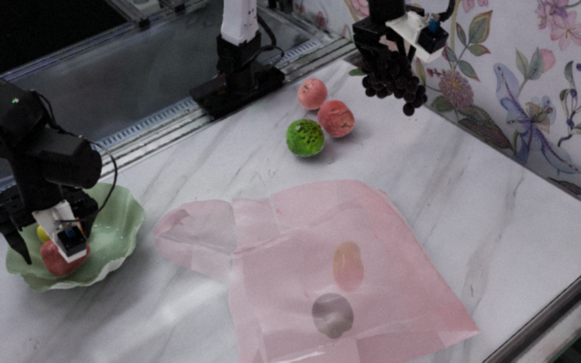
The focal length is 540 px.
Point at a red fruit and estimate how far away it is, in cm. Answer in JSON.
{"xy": [330, 113], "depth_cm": 104.2}
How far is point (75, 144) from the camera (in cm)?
74.0
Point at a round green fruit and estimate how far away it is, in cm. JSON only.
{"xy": [308, 142], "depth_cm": 100.9}
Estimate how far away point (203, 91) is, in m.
1.225
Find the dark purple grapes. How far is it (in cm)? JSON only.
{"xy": [399, 78], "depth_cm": 89.6}
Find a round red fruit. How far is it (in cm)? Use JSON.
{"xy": [309, 98], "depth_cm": 110.9}
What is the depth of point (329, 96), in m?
1.183
